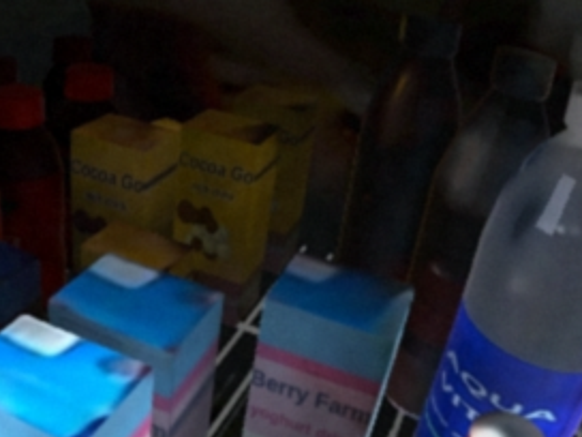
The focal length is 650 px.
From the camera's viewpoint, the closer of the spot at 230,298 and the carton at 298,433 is the carton at 298,433.
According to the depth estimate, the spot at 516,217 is 21.4 centimetres from the camera.
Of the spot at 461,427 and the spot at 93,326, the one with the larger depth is the spot at 461,427.
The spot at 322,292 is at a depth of 22.2 centimetres.
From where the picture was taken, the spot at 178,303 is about 20.5 centimetres away.
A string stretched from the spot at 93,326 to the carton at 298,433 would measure 9.1 centimetres.
